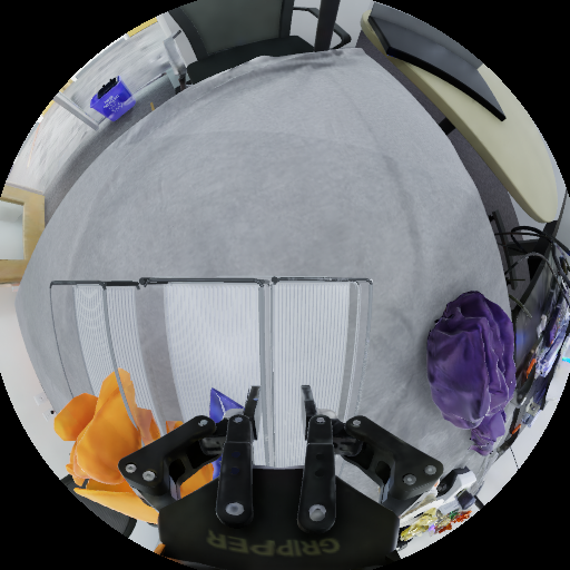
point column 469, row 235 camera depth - 17.4 cm
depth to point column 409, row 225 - 17.3 cm
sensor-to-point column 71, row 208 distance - 16.8 cm
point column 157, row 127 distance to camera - 16.0 cm
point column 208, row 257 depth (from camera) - 17.4 cm
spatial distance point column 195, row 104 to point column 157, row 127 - 5.3 cm
